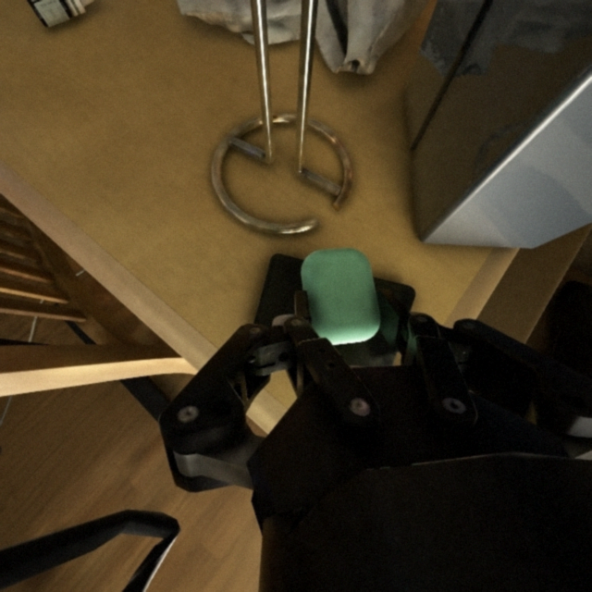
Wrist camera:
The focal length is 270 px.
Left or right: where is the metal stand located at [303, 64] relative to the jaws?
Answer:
left
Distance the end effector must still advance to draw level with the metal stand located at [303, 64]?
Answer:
5.2 centimeters
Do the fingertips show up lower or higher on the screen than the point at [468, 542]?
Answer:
higher
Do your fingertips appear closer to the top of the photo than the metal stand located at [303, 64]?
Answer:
no
